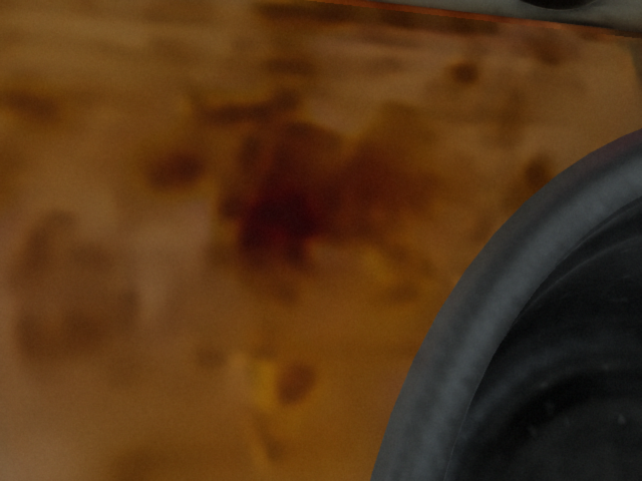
Operator: In this image, which is closer: pixel <426, 470> or pixel <207, 478>?
Robot: Pixel <426, 470>.
Operator: Can you tell how far pixel <7, 239> is from the camera (centimeters)?
Robot: 15.5 centimeters.
Operator: Pixel <601, 94> — depth (centimeters)?
Robot: 20.8 centimeters.
Operator: Which has more distance from the camera: pixel <362, 102> or pixel <421, 348>?
Robot: Pixel <362, 102>.
Operator: What's the depth to pixel <5, 355> (centimeters)?
Robot: 14.9 centimeters.
Operator: How far is pixel <7, 239> away from pixel <421, 348> (centimeters)?
Robot: 10.8 centimeters.
Operator: If I drew a straight line from pixel <362, 102> to pixel <426, 470>, how long would it be (centimeters)?
Robot: 12.2 centimeters.
